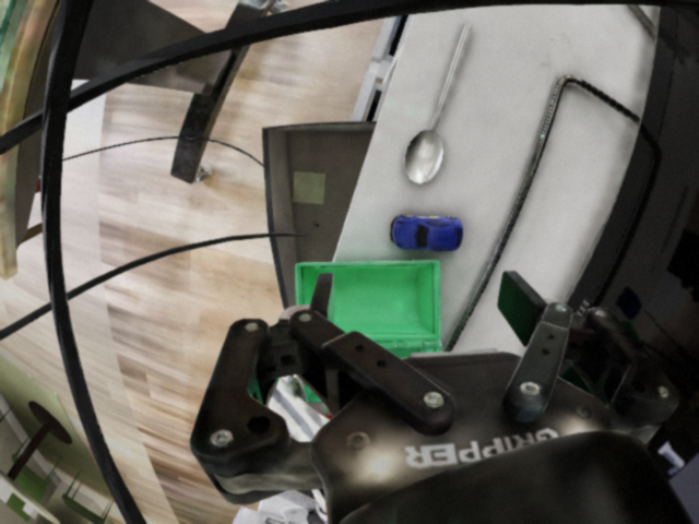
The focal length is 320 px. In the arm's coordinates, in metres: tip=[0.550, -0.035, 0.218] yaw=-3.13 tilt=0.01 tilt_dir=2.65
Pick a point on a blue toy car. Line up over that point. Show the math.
Blue toy car: at (427, 228)
Spot straight below the gripper: (391, 209)
Gap right in the image: about 0.032 m
Gap up in the image: about -0.013 m
Image right, in the arm's axes = (cos(yaw), sin(yaw)) = (cos(-3.13), sin(-3.13)) = (-1.000, -0.012)
Image up, in the arm's axes = (-sin(yaw), cos(yaw)) = (0.012, -1.000)
Move = gap right * image right + gap up * image up = 0.032 * (-1.000, -0.012) + (-0.013) * (0.012, -1.000) = (-0.032, 0.013) m
Goal = tip + move = (0.550, -0.035) + (-0.032, 0.013) = (0.518, -0.022) m
Distance to move = sqrt((-0.032)^2 + 0.013^2) = 0.035 m
Lined up to begin with (within 0.02 m)? 0.035 >= 0.02, so no
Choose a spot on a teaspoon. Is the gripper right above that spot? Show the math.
Teaspoon: at (417, 159)
Spot straight below the gripper: (391, 209)
Gap right in the image: about 0.025 m
Gap up in the image: about 0.048 m
Image right, in the arm's axes = (cos(yaw), sin(yaw)) = (cos(-3.13), sin(-3.13)) = (-1.000, -0.012)
Image up, in the arm's axes = (-sin(yaw), cos(yaw)) = (0.012, -1.000)
Move = gap right * image right + gap up * image up = 0.025 * (-1.000, -0.012) + 0.048 * (0.012, -1.000) = (-0.024, -0.048) m
Goal = tip + move = (0.550, -0.035) + (-0.024, -0.048) = (0.526, -0.083) m
Distance to move = sqrt((-0.024)^2 + (-0.048)^2) = 0.054 m
Lined up (within 0.02 m)? 0.054 >= 0.02, so no
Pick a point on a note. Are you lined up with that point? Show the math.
Note: at (307, 192)
Spot straight below the gripper: (391, 209)
Gap right in the image: about -0.112 m
Gap up in the image: about -0.021 m (measured parallel to the ground, though from here the point appears above the landing spot)
Image right, in the arm's axes = (cos(yaw), sin(yaw)) = (cos(-3.13), sin(-3.13)) = (-1.000, -0.012)
Image up, in the arm's axes = (-sin(yaw), cos(yaw)) = (0.012, -1.000)
Move = gap right * image right + gap up * image up = -0.112 * (-1.000, -0.012) + (-0.021) * (0.012, -1.000) = (0.112, 0.022) m
Goal = tip + move = (0.550, -0.035) + (0.112, 0.022) = (0.662, -0.013) m
Distance to move = sqrt(0.112^2 + 0.022^2) = 0.114 m
Lined up (within 0.02 m)? 0.114 >= 0.02, so no
